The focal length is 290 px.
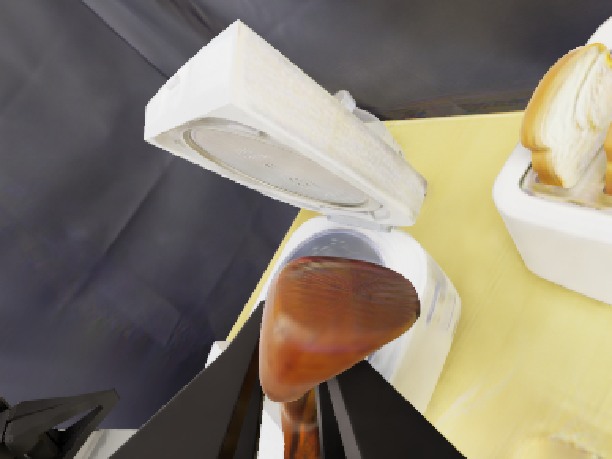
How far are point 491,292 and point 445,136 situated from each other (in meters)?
0.29

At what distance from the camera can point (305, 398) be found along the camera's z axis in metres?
0.12

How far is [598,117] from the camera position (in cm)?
25.0

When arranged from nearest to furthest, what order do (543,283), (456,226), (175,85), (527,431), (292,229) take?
(175,85)
(527,431)
(543,283)
(456,226)
(292,229)

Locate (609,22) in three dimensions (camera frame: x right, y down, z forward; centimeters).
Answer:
(26.3, -18.0, 27.1)

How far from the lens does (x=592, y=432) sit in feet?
0.90

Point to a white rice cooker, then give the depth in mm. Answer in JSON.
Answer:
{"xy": [220, 92], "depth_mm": 144}

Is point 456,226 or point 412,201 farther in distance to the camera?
point 456,226

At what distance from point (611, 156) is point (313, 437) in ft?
0.85

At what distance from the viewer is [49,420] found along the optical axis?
0.23m

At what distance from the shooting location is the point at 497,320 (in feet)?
1.18

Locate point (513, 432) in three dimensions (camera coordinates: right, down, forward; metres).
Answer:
(0.212, 0.210, 0.307)

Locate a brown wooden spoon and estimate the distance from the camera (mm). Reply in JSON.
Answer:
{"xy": [319, 320], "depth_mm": 45}

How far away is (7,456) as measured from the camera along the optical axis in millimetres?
211

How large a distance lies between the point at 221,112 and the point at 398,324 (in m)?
0.14

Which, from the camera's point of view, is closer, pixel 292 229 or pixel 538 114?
pixel 538 114

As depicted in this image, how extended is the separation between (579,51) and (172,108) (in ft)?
1.02

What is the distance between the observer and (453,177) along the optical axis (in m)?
0.49

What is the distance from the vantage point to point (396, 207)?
0.748 feet
